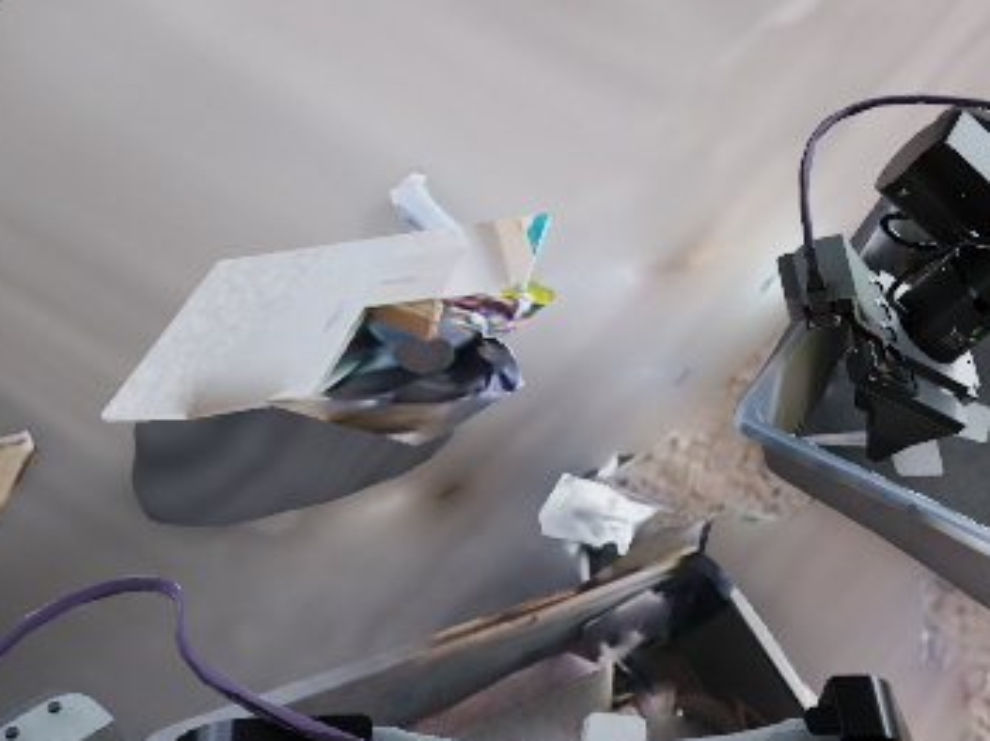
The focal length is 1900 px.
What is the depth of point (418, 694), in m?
1.10
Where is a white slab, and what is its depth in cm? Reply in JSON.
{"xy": [243, 308], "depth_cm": 112.8}
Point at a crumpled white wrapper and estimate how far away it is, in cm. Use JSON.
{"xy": [613, 508], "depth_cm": 126.9}
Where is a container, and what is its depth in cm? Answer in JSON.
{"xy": [399, 378], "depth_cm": 120.1}
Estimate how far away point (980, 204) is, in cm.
118.4
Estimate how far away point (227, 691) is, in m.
0.67
